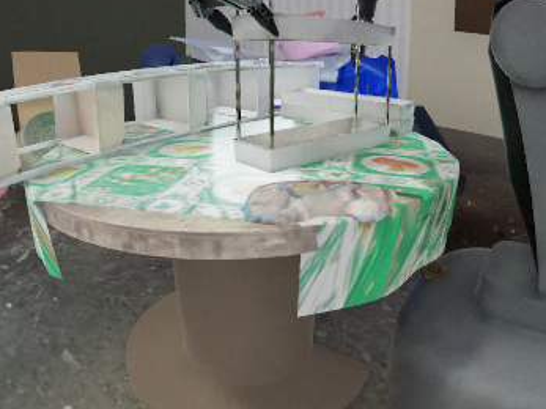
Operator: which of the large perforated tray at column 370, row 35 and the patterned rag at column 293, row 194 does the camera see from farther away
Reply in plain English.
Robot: The large perforated tray is more distant.
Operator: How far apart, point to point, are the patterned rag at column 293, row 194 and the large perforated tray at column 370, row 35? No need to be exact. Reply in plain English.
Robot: Roughly 15 in in a straight line.
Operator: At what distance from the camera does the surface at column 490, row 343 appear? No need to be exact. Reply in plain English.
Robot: Roughly 24 in.
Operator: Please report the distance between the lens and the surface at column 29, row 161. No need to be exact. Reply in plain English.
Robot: The camera is 71 in from the surface at column 29, row 161.
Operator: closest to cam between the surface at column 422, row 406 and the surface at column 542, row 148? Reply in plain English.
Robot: That's the surface at column 542, row 148.
